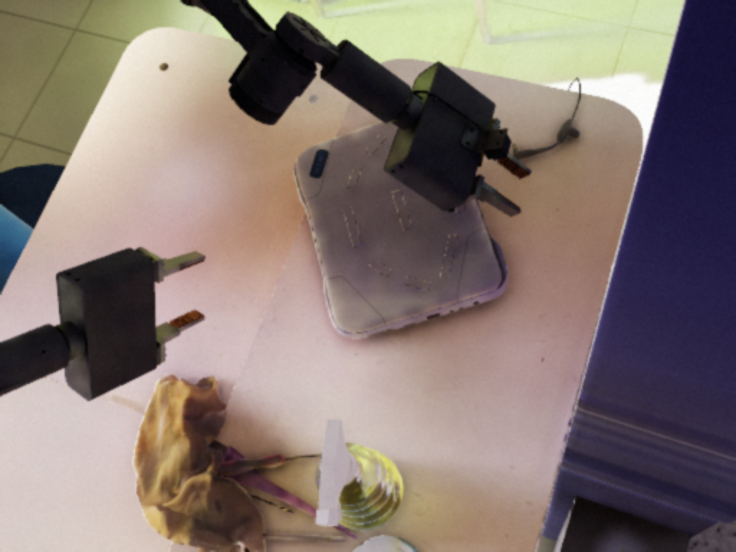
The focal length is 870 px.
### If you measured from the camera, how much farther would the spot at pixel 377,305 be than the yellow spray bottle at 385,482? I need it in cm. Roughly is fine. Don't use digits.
Fourteen centimetres.

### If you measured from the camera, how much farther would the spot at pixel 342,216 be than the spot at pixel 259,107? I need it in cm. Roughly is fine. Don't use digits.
Seventeen centimetres.

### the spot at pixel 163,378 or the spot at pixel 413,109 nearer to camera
The spot at pixel 413,109.

